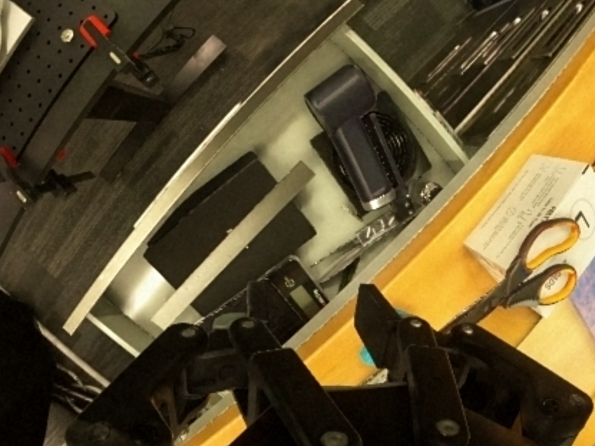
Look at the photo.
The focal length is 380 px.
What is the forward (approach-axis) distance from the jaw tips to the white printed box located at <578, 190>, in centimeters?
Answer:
9.8 cm
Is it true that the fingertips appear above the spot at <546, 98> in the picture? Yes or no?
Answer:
no
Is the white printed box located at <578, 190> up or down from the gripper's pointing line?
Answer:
up
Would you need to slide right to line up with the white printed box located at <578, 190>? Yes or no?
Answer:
yes
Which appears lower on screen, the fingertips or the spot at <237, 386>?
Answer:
the spot at <237, 386>
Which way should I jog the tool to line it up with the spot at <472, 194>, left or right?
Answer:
right
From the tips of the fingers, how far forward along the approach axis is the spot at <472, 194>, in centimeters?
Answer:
20.0 cm
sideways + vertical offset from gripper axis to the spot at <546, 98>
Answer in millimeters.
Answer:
327 mm to the right; 142 mm up
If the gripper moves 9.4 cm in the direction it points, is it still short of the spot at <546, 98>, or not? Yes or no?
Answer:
yes
